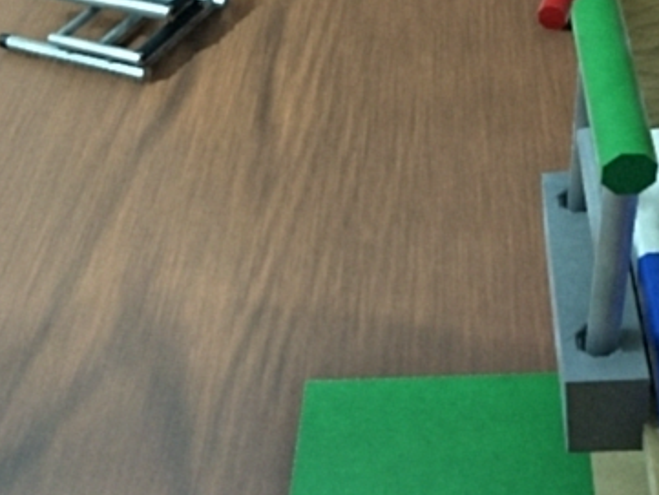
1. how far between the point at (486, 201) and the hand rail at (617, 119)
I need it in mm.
Estimated: 191 mm.
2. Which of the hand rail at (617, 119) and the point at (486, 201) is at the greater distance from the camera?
The more distant is the point at (486, 201).
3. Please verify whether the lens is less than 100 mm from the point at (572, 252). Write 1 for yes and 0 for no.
0
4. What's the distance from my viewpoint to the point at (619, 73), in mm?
Roughly 220 mm.
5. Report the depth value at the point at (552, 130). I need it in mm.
423 mm.
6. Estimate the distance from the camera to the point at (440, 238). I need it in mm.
It's roughly 389 mm from the lens.
